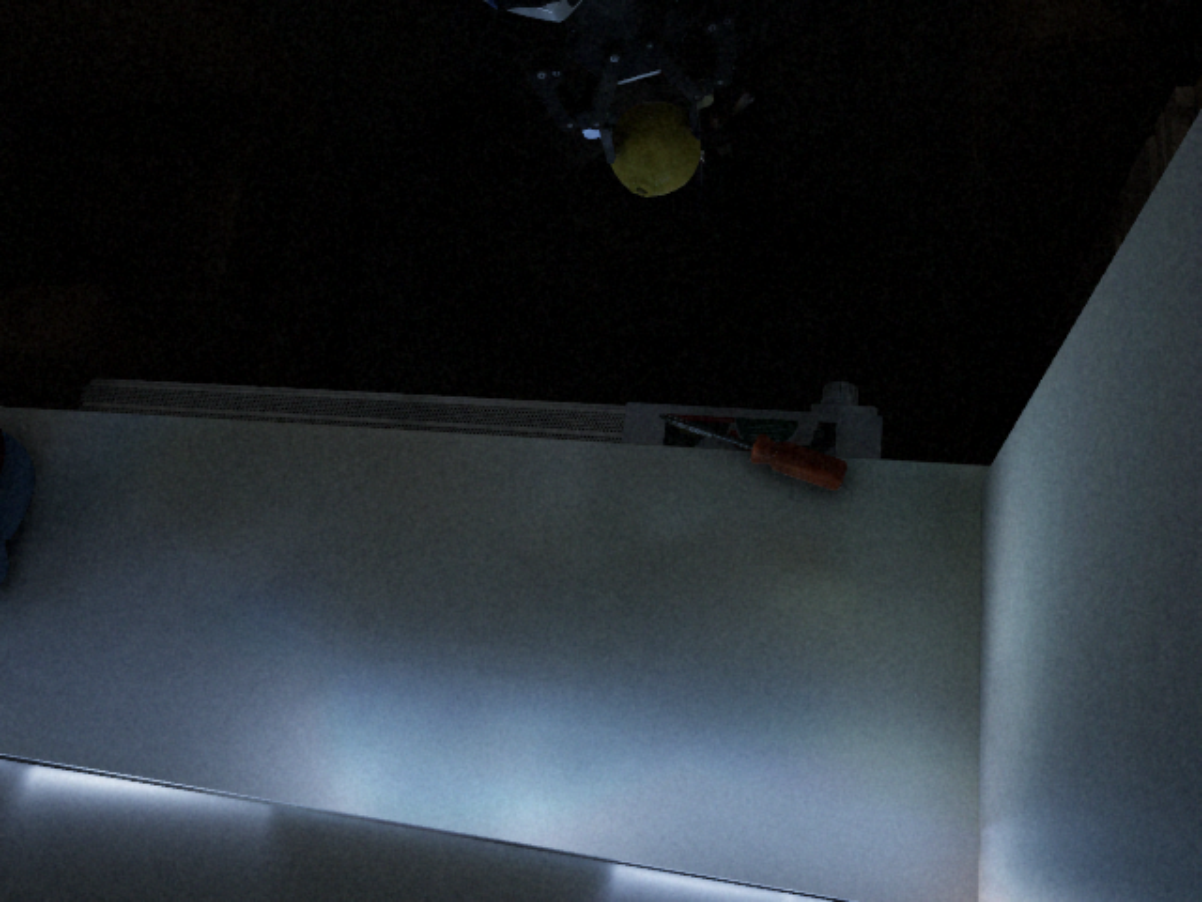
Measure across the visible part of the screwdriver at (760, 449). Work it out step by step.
Actual span ≈ 18.9 cm
Endpoints: (659, 415), (843, 477)
Apparent span = √((843 − 659)² + (477 − 415)²) = 194 px
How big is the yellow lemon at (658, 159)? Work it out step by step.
Actual span ≈ 6.6 cm
Endpoints: (632, 107), (674, 190)
Apparent span = √((674 − 632)² + (190 − 107)²) = 93 px
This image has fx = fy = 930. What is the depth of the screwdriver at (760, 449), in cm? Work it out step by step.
Distance from the camera = focal length × actual span ÷ apparent span = 930 × 18.9 ÷ 194 = 90.6 cm
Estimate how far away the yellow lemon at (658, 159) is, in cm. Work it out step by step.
Distance from the camera = focal length × actual span ÷ apparent span = 930 × 6.6 ÷ 93 = 66.0 cm
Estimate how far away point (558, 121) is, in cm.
64.1
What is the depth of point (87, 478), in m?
1.066
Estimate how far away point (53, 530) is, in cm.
105.1
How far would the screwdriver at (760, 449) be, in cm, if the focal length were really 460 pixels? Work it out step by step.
Distance from the camera = focal length × actual span ÷ apparent span = 460 × 18.9 ÷ 194 = 44.8 cm
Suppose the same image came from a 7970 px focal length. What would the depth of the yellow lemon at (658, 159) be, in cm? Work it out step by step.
Distance from the camera = focal length × actual span ÷ apparent span = 7970 × 6.6 ÷ 93 = 565.6 cm
